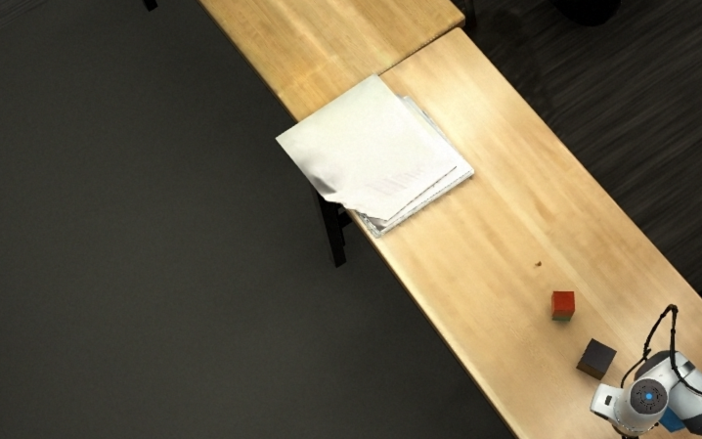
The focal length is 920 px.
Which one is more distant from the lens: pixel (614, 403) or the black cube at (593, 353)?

Between pixel (614, 403) and the black cube at (593, 353), the more distant from the lens is the black cube at (593, 353).

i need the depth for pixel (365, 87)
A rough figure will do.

The distance from the camera to pixel (365, 87) is 9 ft.

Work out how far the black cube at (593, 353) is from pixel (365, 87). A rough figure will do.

Going straight from the black cube at (593, 353) to pixel (365, 87) covers 3 ft.

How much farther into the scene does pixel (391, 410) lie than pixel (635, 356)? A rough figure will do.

Seen from the camera, pixel (391, 410) lies further off than pixel (635, 356) by about 3 ft.

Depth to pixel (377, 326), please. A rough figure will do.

The z-distance from the camera to pixel (377, 326) is 11 ft.

